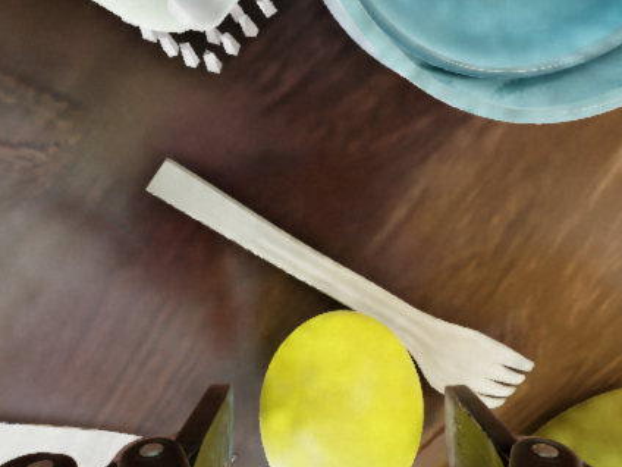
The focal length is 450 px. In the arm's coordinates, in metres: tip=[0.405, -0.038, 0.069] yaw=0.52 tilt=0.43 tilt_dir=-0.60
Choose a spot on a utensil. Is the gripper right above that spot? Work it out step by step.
Utensil: at (440, 342)
Where the gripper would land: (323, 363)
Error right in the picture ≈ 0.038 m
Error up in the picture ≈ 0.010 m
Picture right, in the arm's axes = (cos(yaw), sin(yaw)) = (cos(0.52), sin(0.52)) = (0.868, 0.497)
Picture up, in the arm's axes = (-sin(yaw), cos(yaw)) = (-0.497, 0.868)
Move = error right * picture right + error up * picture up = 0.038 * (0.868, 0.497) + 0.010 * (-0.497, 0.868) = (0.028, 0.028) m
New position = tip + move = (0.405, -0.038) + (0.028, 0.028) = (0.433, -0.010) m
Distance to move = sqrt(0.028^2 + 0.028^2) = 0.040 m
Lined up (within 0.02 m)? 0.040 >= 0.02, so no
